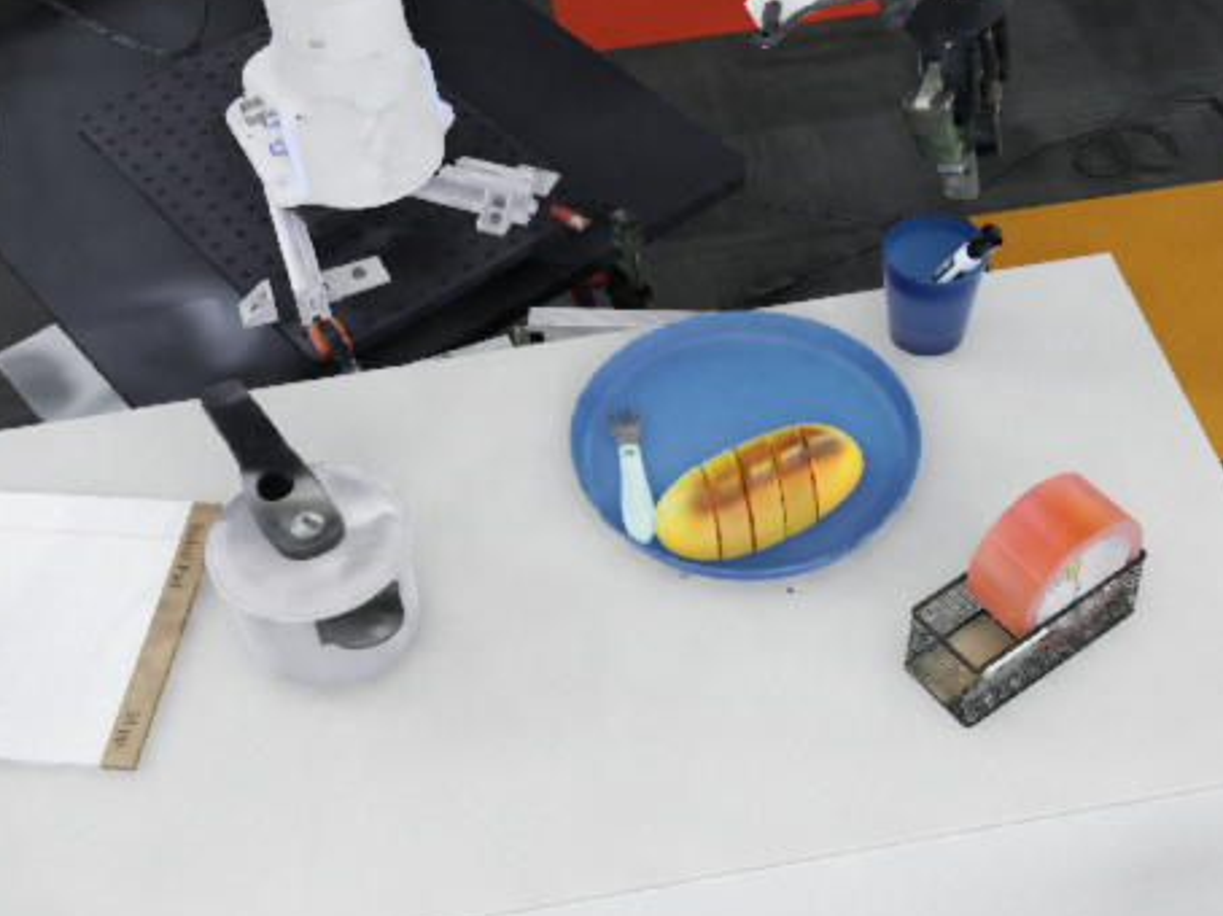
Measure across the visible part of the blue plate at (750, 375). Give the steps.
True span ≈ 24.7 cm
Edge pixels: (569, 445), (920, 445)
Span in the image = 920 − 569 = 351 px
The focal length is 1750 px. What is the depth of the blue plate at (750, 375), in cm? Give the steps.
Depth = focal length × true span ÷ span in the image = 1750 × 24.7 ÷ 351 = 123.1 cm
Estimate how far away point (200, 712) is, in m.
1.13
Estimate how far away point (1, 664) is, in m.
1.15
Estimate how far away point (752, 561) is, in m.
1.17
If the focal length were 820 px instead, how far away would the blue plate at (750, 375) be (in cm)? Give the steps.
Depth = focal length × true span ÷ span in the image = 820 × 24.7 ÷ 351 = 57.7 cm
